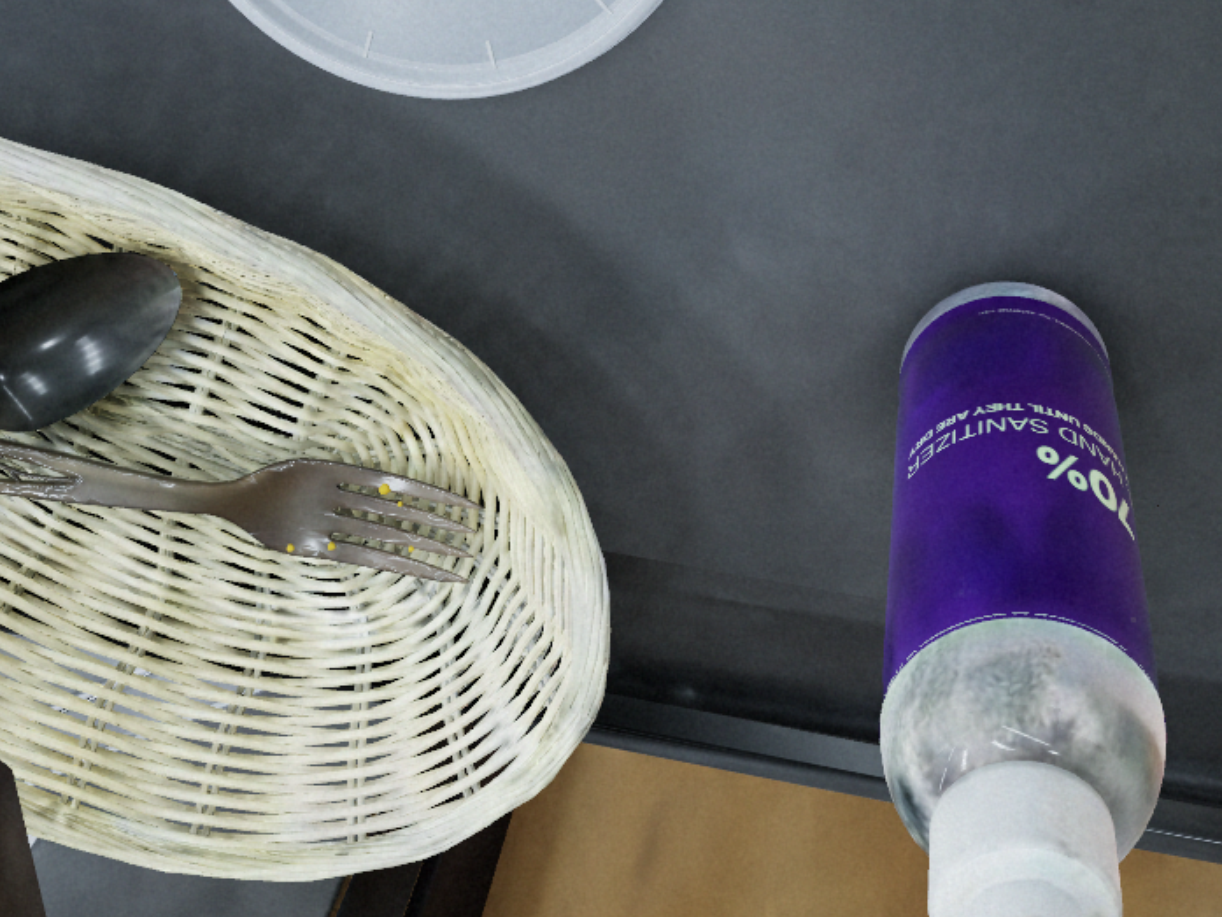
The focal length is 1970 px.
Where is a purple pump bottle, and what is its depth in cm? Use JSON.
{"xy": [989, 376], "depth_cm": 38.4}
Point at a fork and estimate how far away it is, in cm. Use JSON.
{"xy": [304, 509], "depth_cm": 45.6}
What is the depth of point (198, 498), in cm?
44.7
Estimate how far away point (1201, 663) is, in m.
0.464
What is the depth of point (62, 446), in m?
0.462
